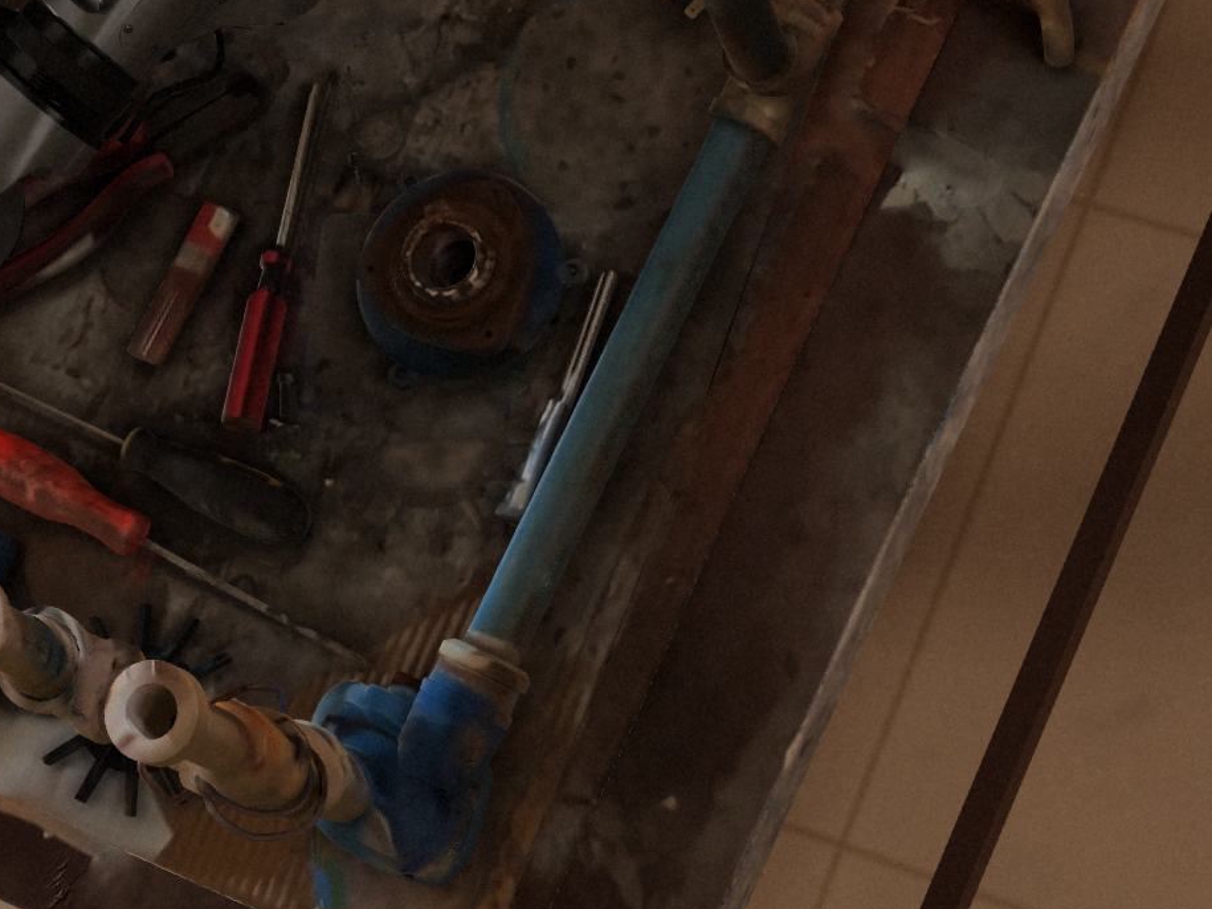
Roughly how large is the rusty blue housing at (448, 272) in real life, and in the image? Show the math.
Physical size ~ 10.1 cm
Edge pixels: (368, 328), (545, 207)
Size in pixels = sqrt((545 - 368)**2 + (328 - 207)**2) = 214 px
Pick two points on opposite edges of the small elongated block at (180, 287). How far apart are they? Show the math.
Physical size ~ 8.3 cm
Edge pixels: (142, 360), (224, 206)
Size in pixels = sqrt((224 - 142)**2 + (360 - 206)**2) = 174 px
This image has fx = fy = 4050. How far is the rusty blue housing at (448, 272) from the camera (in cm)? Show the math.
Distance = focal length * physical size / size in pixels = 4050 * 10.1 / 214 = 191.1 cm
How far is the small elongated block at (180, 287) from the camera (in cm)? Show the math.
Distance = focal length * physical size / size in pixels = 4050 * 8.3 / 174 = 193.2 cm
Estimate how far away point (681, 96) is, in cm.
191.0
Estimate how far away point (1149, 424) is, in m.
2.364
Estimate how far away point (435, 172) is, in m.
1.933
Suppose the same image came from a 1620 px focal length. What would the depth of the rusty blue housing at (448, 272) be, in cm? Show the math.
Distance = focal length * physical size / size in pixels = 1620 * 10.1 / 214 = 76.5 cm
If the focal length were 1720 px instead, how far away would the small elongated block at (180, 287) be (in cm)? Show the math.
Distance = focal length * physical size / size in pixels = 1720 * 8.3 / 174 = 82.0 cm
